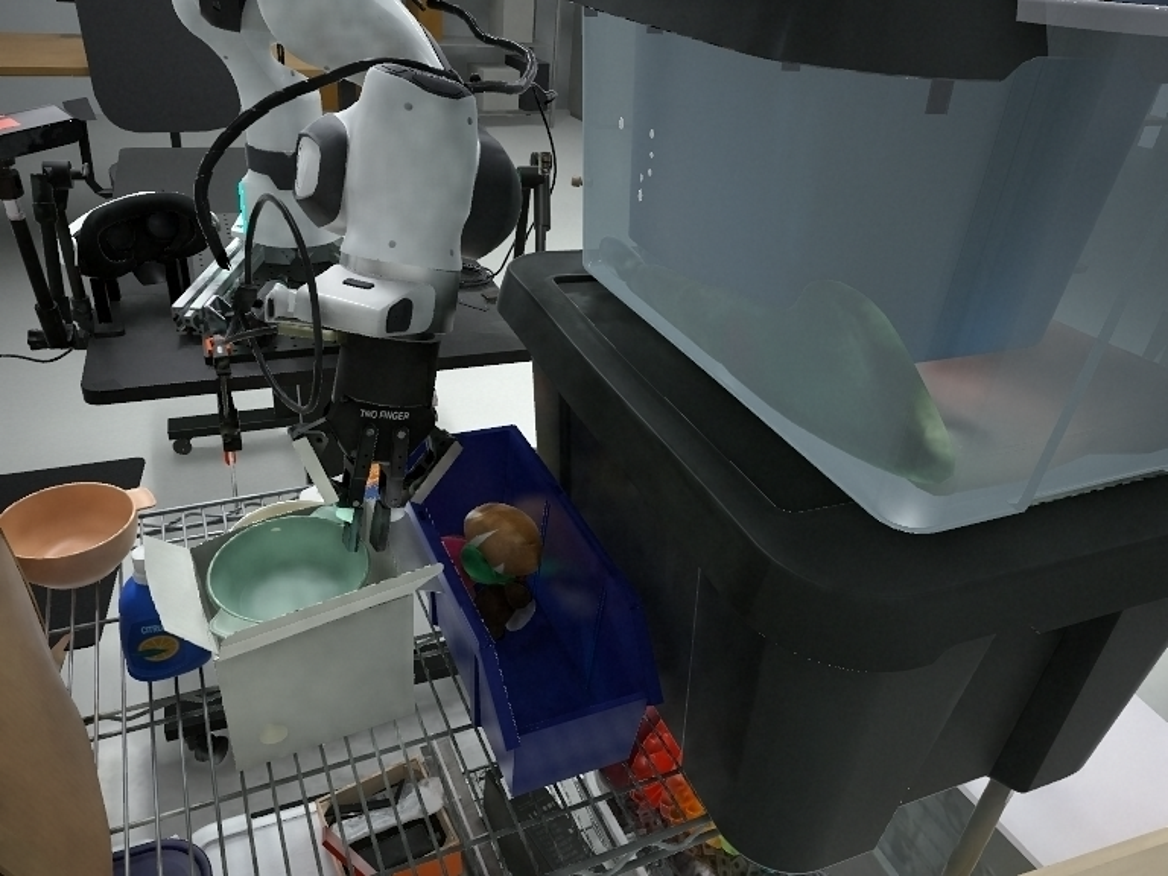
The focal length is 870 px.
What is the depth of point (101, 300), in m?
1.20
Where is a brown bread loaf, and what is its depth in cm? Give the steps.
Pixel: (520, 545)
Edges: (485, 558), (529, 517)
Size in the image = sqrt((529 - 485)^2 + (558 - 517)^2) = 60 px
Actual size: about 5.5 cm
Depth = focal length * actual size / size in the image = 870 * 5.5 / 60 = 79.8 cm
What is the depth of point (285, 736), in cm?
67.0
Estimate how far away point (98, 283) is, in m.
1.18
